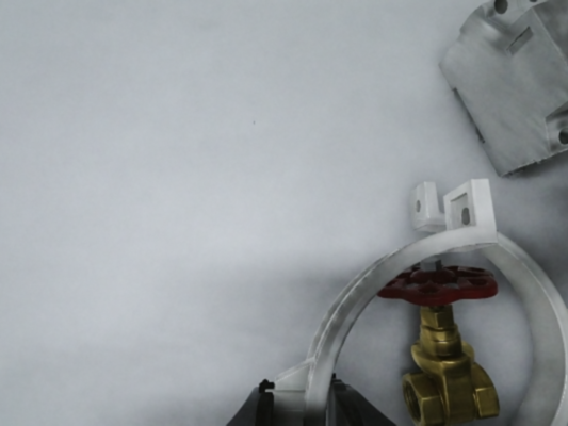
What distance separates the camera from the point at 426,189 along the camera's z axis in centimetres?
17.2

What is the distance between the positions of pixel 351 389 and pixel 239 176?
122 mm

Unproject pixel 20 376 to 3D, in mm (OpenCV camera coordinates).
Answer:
(-129, 80, 171)

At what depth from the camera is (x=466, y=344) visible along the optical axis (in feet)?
0.530

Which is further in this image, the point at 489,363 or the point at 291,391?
the point at 489,363

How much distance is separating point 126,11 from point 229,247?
0.518 feet

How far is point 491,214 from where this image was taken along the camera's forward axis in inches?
4.41

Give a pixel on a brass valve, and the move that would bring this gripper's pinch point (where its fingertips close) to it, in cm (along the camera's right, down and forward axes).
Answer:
(433, 402), offset (5.9, 1.9, 3.5)

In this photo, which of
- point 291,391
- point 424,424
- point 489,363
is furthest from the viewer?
point 489,363

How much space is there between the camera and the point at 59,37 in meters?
0.209

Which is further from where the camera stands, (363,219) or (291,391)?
(363,219)

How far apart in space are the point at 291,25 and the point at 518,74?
124mm

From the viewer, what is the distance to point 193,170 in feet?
0.635

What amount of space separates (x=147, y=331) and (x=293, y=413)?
0.105 meters

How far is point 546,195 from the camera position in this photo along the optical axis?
194 millimetres

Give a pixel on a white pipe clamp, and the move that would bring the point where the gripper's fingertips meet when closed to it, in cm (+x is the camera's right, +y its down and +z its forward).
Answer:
(293,403), offset (-0.1, -0.7, -1.4)

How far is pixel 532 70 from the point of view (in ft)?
0.500

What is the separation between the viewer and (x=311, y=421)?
98 mm

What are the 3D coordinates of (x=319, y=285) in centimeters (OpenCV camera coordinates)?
(1.8, 3.7, 18.3)
